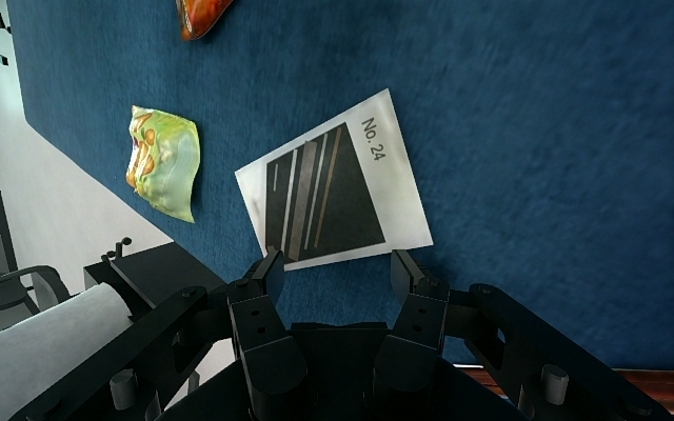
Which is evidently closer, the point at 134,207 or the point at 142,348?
the point at 142,348

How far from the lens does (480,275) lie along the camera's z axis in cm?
14.4

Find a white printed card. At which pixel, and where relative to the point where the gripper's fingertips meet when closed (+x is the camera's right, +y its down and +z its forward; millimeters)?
[353,175], offset (10, -54, 13)

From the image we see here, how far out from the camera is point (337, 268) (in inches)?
7.52

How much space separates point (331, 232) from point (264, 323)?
11.0 cm

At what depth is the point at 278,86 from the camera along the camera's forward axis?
0.184m

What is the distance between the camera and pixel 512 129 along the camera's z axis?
12.4cm

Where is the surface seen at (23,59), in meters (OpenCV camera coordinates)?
(-0.471, -0.227, 0.401)

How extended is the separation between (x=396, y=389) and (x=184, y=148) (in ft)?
0.810

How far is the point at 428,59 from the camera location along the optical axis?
135 millimetres

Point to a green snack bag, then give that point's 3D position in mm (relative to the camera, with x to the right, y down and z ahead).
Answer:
[167,147], at (-146, -54, 230)

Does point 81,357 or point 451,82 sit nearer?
point 451,82

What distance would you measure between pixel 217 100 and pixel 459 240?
207 millimetres

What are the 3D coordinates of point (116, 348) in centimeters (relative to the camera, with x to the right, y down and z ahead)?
(-6.1, 3.8, 7.4)

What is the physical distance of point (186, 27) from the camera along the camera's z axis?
203 millimetres

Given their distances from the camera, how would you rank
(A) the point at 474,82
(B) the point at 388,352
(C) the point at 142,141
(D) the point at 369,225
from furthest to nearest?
(C) the point at 142,141 → (D) the point at 369,225 → (A) the point at 474,82 → (B) the point at 388,352

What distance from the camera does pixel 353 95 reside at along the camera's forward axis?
0.159m

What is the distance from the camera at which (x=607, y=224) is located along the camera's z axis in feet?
0.376

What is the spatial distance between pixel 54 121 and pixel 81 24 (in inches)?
7.07
